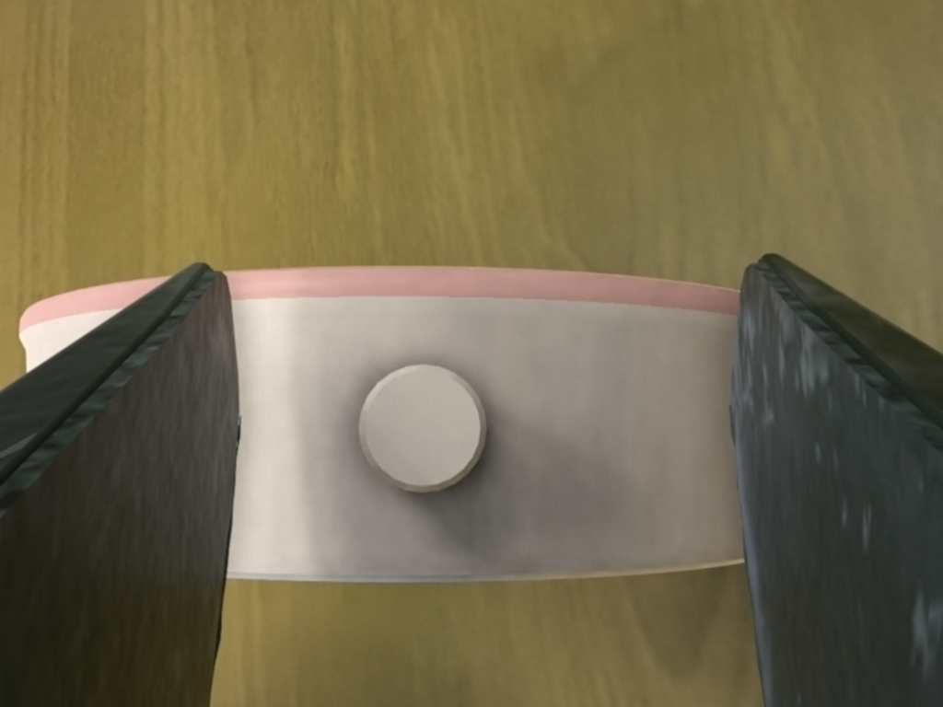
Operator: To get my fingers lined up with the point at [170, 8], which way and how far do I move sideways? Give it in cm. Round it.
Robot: left 8
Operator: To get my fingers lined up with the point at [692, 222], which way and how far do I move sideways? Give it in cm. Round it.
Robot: right 4
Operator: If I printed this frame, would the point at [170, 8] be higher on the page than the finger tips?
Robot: yep
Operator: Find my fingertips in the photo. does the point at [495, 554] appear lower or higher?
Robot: lower
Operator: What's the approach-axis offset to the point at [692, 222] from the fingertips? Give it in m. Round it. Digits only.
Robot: 0.10
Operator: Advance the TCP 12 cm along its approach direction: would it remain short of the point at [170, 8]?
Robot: yep
